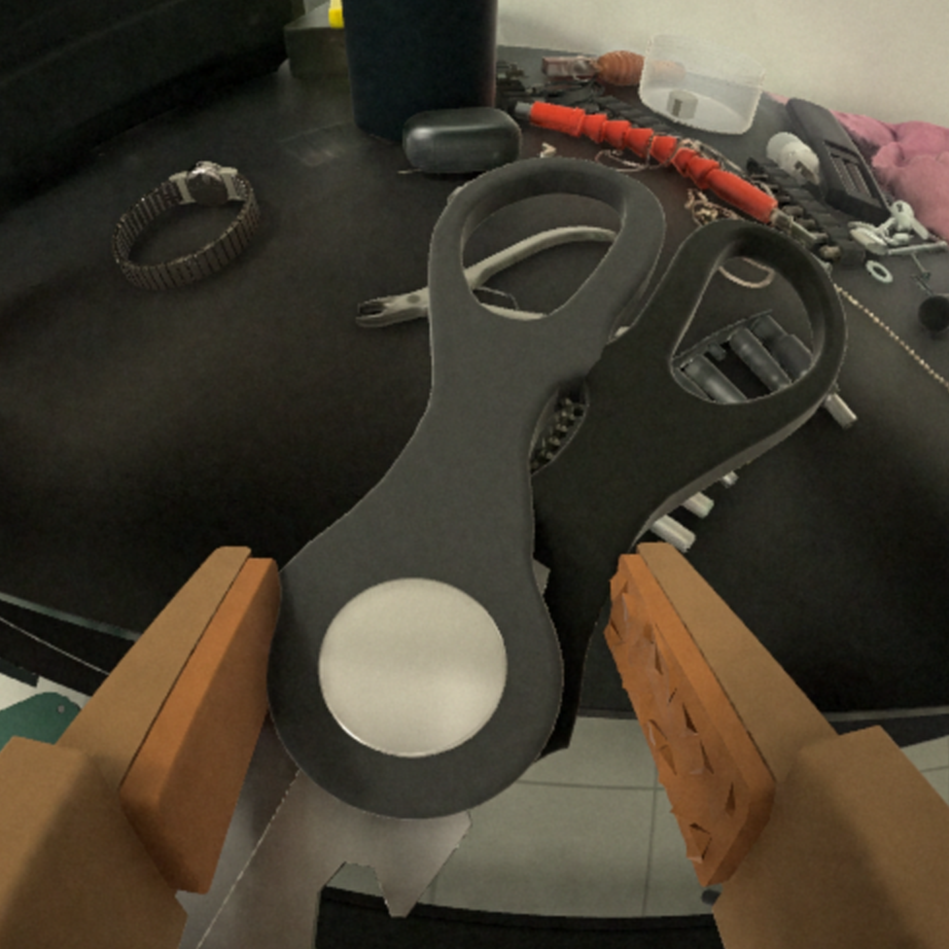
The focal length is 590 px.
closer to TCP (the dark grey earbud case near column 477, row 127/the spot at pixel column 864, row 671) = the spot at pixel column 864, row 671
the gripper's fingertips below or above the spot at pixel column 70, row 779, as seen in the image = above
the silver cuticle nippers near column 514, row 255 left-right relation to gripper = right
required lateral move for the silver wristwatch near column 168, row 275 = left
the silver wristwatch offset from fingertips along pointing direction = 17.7 cm
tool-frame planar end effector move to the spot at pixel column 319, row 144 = left by 6.8 cm, up by 11.0 cm
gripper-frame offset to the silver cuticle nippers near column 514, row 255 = right by 2.9 cm, up by 4.1 cm, forward by 18.1 cm
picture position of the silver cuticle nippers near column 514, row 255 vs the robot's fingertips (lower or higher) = higher
